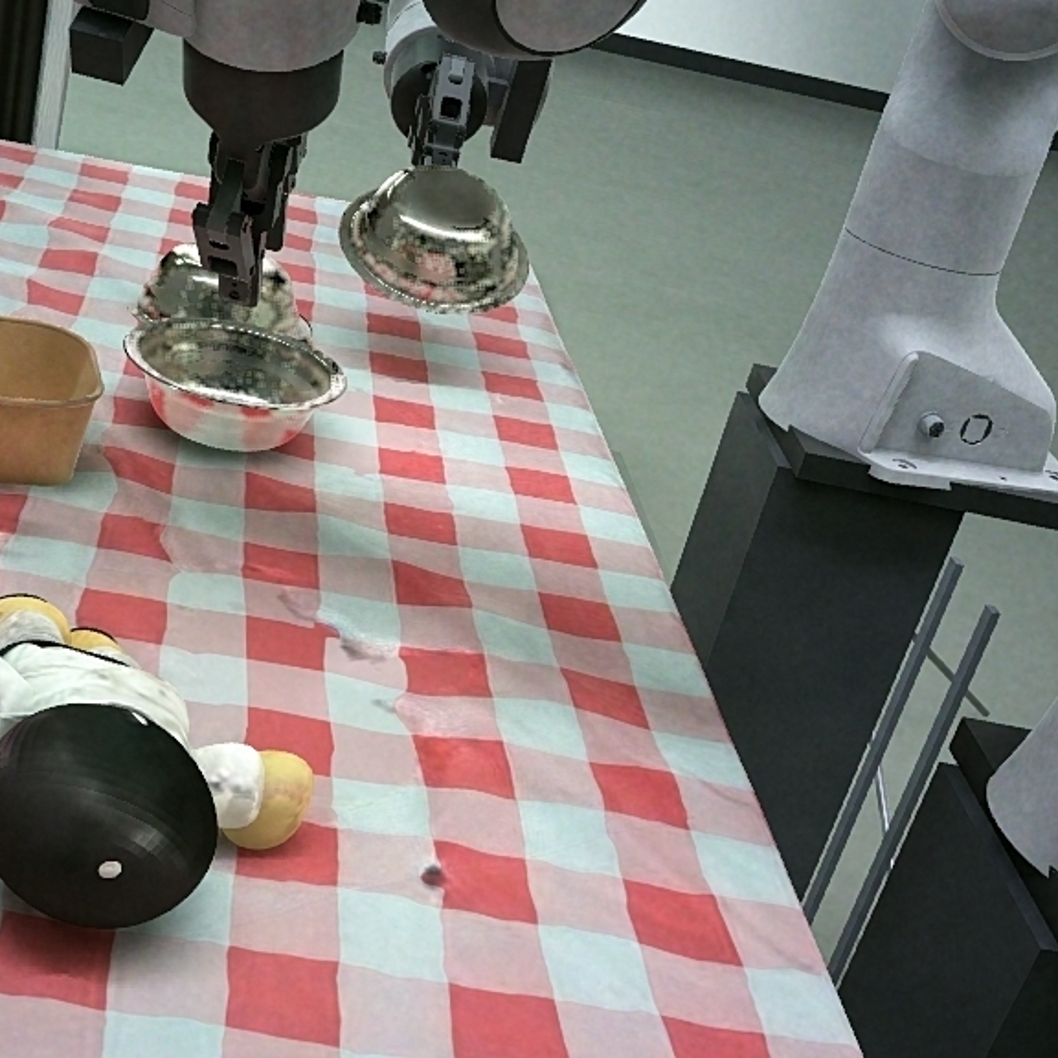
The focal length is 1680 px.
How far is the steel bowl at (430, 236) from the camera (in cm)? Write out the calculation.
Actual span ≈ 10.8 cm
Edges: (365, 281), (508, 209)
Span in pixels = sqrt((508 - 365)^2 + (281 - 209)^2) = 160 px
Distance = focal length * actual span / span in pixels = 1680 * 10.8 / 160 = 113.4 cm
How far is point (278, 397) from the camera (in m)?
1.039
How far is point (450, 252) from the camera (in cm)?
109.4
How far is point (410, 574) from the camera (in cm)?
88.5
